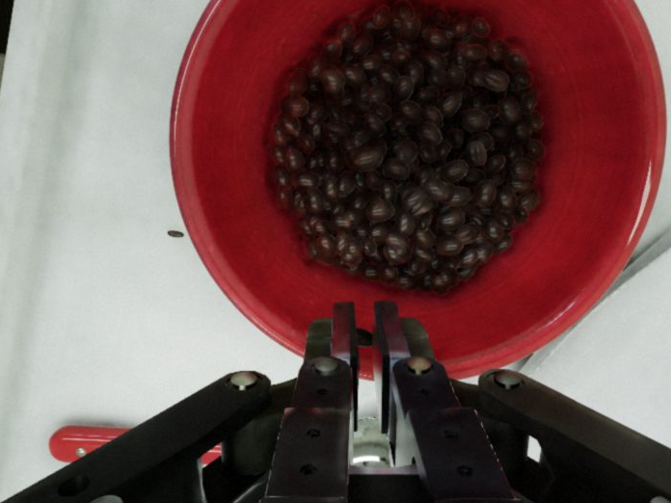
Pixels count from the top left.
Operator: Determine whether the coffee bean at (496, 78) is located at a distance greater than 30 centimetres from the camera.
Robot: no
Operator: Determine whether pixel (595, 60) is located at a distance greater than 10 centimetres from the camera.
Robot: yes
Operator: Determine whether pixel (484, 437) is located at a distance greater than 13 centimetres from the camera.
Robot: no
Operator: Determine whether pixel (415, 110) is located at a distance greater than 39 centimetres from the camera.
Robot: no
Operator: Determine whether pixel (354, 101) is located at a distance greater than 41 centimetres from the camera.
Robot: no
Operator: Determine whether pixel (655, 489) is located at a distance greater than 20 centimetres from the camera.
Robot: no
